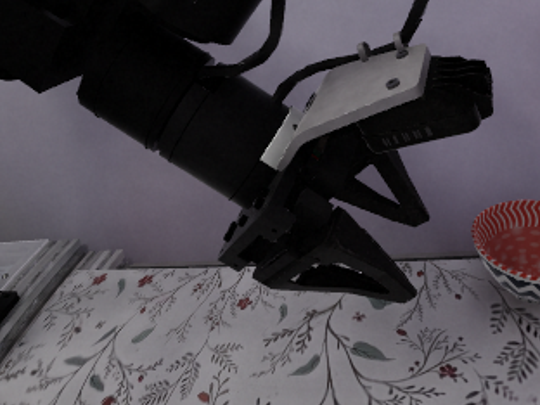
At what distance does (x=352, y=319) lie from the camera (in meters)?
0.327

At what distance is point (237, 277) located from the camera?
408 mm

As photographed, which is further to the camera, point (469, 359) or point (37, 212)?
point (37, 212)

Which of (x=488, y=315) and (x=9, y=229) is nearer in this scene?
(x=488, y=315)

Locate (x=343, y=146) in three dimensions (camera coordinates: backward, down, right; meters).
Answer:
(-0.206, -0.027, 0.035)

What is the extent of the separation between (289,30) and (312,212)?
253mm

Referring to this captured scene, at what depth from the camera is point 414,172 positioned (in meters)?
0.412

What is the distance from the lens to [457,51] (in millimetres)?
347

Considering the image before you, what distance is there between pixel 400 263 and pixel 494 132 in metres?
0.159

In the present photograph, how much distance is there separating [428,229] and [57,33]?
39.2 cm

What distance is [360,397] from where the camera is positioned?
0.258 meters

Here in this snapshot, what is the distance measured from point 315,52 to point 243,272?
0.716 feet

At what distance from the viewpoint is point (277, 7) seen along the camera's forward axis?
0.537 ft

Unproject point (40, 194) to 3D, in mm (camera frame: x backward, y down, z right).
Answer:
(-536, -16, -315)

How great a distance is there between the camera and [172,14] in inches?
6.67

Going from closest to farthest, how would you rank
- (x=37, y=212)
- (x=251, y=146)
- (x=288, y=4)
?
(x=251, y=146) → (x=288, y=4) → (x=37, y=212)

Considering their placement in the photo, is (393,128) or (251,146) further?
(251,146)

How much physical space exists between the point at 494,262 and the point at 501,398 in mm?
97

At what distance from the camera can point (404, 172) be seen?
0.789ft

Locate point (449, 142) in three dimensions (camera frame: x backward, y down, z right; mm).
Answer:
(-389, -60, 171)

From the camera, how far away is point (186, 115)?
19.1cm

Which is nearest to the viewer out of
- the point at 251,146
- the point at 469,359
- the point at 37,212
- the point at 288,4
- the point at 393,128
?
the point at 393,128

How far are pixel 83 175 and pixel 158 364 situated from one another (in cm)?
28.1
